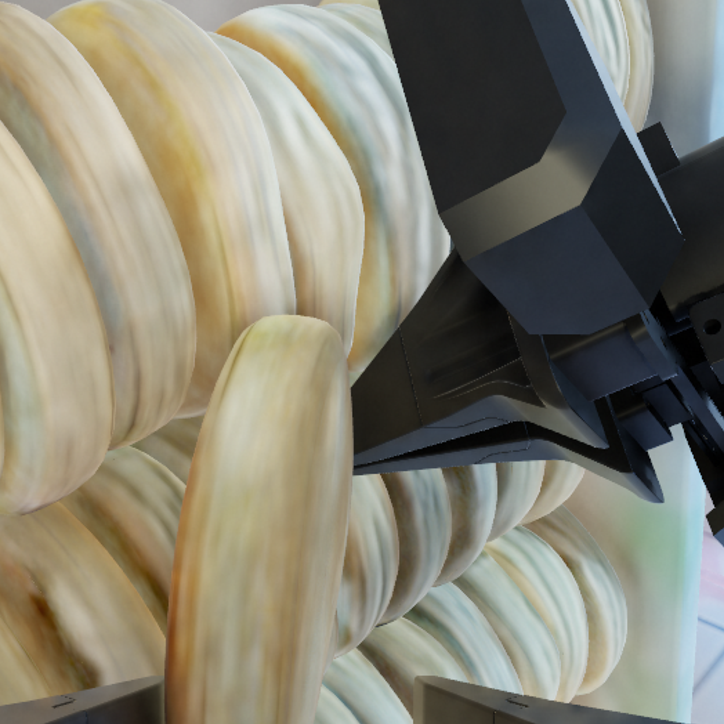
Would the point at (625, 196) be more than 2.4 in from the camera in this shot? (yes/no)
Yes

I want the depth gap: how far behind the point at (220, 101) is the point at (120, 495)? I need it in inches.
~1.7 in

Along the viewing direction, how far away is the point at (167, 129)? I need it in inches.
~8.0 in

How far are the point at (625, 196) and the point at (167, 129) from each other? I need it in inches.
~3.8 in

Compared to the point at (424, 91), how much farther from the lens is the point at (489, 670)? I need it in inches.
~8.5 in

